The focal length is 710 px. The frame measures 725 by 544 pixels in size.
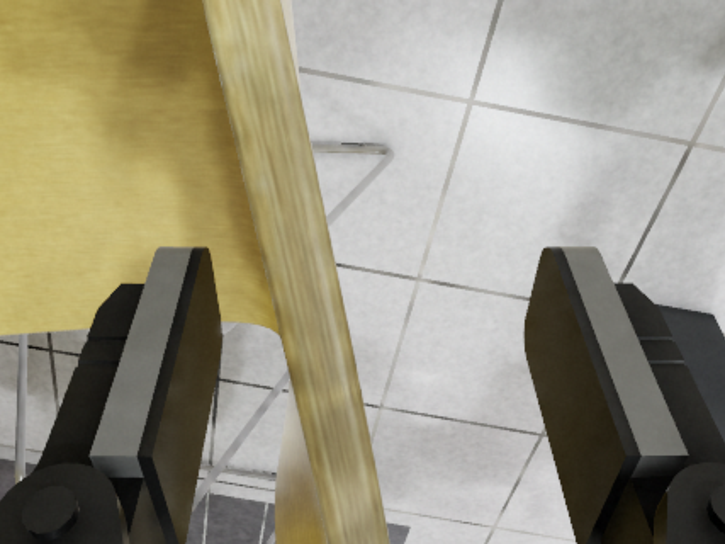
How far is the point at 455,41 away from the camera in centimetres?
89.1

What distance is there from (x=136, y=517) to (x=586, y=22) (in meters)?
0.91

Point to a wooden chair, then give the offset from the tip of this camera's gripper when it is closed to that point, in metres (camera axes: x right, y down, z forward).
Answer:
(226,459), offset (-0.172, 0.229, 0.781)

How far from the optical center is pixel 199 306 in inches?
3.84

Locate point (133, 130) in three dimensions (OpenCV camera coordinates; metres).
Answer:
(-0.163, -0.101, 0.504)

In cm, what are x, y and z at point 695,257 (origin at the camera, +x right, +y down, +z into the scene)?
(48.9, -2.1, 106.5)

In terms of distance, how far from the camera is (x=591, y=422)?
0.282 ft

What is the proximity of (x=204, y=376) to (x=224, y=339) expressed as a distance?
44.92 inches

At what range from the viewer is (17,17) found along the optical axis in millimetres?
452

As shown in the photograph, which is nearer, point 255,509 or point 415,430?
point 415,430

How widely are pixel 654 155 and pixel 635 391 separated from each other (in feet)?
3.19

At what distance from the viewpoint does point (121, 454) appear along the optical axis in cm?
7.5

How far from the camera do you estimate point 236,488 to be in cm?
147.0

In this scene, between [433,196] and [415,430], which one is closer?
[433,196]

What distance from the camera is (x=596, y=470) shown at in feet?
0.28

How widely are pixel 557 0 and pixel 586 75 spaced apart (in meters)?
0.10

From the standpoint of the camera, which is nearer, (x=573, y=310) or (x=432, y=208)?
(x=573, y=310)

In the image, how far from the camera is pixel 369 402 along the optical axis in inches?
50.82
